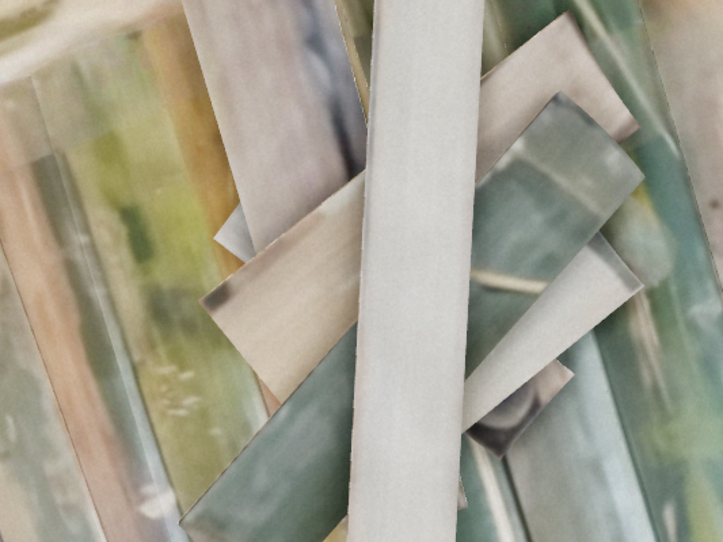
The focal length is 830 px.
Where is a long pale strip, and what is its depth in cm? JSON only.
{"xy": [438, 73], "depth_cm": 30.1}
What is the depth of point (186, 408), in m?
0.37
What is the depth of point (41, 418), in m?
0.38
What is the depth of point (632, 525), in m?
0.35
